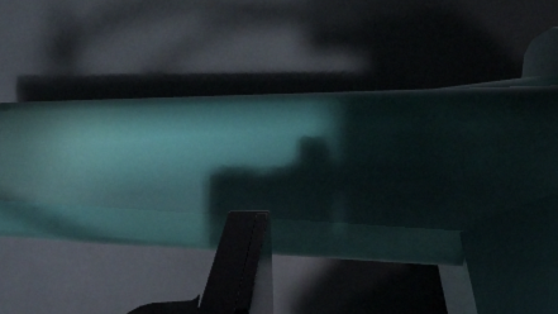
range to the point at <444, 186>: 27 centimetres.
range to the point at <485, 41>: 43 centimetres.
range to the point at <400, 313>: 44 centimetres.
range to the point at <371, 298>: 44 centimetres.
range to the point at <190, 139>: 26 centimetres.
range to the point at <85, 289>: 46 centimetres.
